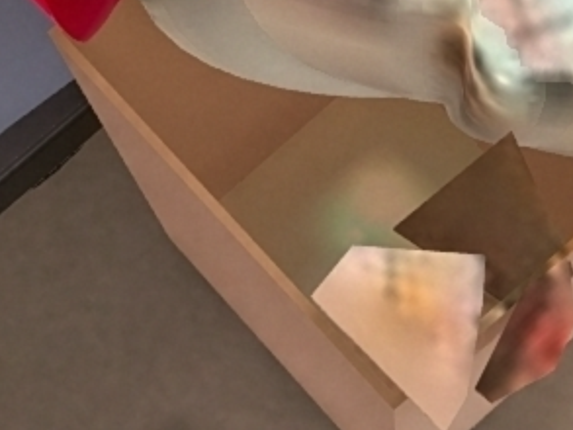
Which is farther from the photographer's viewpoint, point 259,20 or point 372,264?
point 259,20

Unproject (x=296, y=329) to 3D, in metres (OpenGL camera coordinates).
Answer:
(0.004, -0.047, -0.503)

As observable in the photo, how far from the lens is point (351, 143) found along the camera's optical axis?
0.743 m

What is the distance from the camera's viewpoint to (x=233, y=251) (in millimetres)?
489

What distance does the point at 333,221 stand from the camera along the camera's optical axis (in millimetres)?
728

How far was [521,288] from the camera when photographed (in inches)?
17.08

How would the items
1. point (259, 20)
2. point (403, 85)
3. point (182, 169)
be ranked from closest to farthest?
point (182, 169)
point (259, 20)
point (403, 85)

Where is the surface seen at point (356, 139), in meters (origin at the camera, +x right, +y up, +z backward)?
(0.043, 0.046, -0.744)

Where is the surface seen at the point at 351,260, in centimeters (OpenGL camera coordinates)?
(2.3, -1.6, -43.2)

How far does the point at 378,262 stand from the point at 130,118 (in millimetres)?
113

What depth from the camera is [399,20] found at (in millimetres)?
457

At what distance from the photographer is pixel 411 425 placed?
0.489 meters

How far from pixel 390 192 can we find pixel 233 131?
110 millimetres

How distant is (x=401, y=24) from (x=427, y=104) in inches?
11.44

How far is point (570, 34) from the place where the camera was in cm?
42.1

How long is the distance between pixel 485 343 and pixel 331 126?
312mm

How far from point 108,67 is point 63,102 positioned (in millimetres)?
58

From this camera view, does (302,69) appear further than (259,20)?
Yes

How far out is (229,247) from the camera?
1.610ft

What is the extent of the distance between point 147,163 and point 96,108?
0.123 feet

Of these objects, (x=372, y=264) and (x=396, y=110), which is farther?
(x=396, y=110)

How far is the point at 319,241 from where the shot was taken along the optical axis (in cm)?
72.5

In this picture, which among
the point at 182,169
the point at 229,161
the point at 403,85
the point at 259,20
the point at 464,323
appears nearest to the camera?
the point at 464,323
